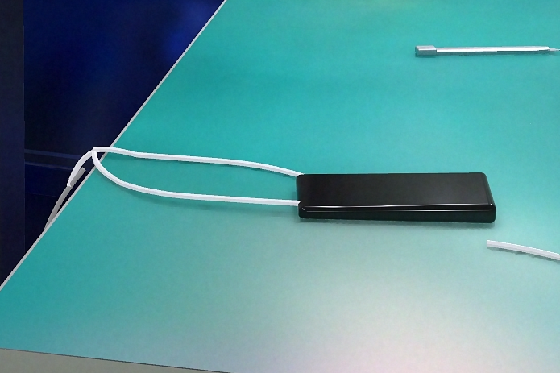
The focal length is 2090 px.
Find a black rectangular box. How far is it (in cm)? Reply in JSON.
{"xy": [317, 195], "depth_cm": 168.2}
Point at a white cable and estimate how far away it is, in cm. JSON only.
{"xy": [554, 254], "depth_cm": 159.7}
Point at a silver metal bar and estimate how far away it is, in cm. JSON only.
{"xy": [441, 52], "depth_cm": 211.8}
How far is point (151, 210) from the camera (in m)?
1.672
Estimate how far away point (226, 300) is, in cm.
150.5
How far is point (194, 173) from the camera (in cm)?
175.9
